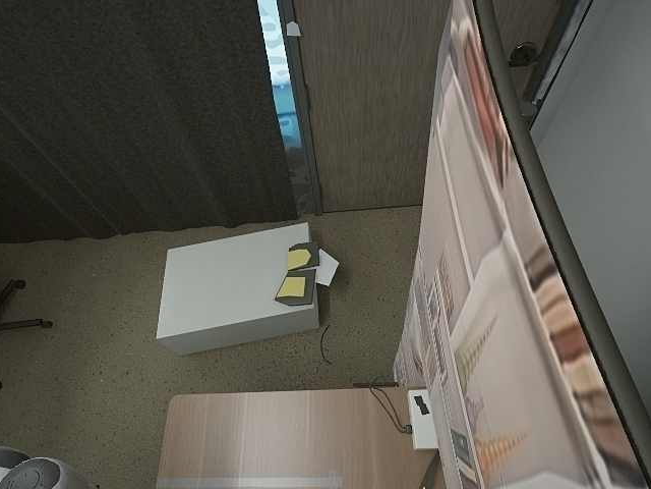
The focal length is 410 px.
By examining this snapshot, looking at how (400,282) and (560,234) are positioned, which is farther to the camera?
(400,282)

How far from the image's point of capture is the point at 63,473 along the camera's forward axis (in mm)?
555

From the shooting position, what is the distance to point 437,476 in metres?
1.003

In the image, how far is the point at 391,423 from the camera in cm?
107.0

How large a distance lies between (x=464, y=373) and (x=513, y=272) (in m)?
0.255

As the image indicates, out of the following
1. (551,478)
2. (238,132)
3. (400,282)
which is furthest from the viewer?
(400,282)

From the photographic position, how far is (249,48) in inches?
59.15

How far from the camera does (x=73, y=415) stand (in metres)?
2.035

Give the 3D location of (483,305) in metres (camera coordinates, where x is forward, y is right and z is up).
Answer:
(0.513, 0.198, -0.076)

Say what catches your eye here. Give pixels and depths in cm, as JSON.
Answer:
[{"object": "white rectangular box", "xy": [253, 303], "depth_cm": 194.0}, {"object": "white power outlet box", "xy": [419, 429], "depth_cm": 101.4}]

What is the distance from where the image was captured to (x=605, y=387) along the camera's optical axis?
294mm

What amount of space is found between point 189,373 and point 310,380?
24.87 inches

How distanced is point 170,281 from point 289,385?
0.790m

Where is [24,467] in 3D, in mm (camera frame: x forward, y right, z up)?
(546, -407, -301)

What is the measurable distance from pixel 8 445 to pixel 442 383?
2.277 m

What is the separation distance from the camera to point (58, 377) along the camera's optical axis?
213.7 cm

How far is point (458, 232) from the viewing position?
596 millimetres
